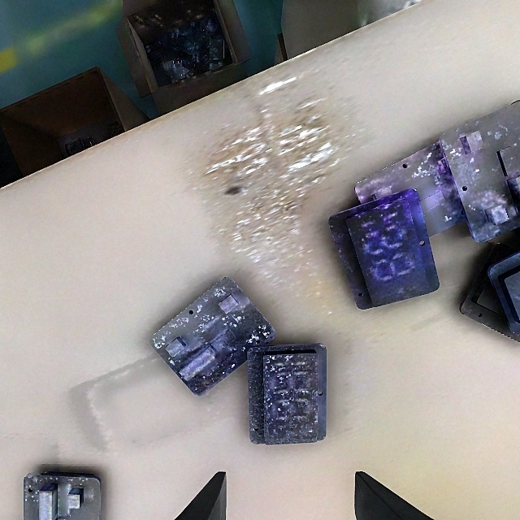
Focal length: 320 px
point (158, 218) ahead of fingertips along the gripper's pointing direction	35 mm
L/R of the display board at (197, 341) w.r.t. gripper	left
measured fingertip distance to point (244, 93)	146 mm
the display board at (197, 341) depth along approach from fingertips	31 mm
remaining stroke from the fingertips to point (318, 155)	35 mm
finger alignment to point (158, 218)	left by 52 mm, up by 91 mm
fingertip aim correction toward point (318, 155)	right by 14 mm, up by 117 mm
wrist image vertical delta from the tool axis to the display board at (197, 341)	up by 40 mm
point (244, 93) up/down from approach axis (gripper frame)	up by 141 mm
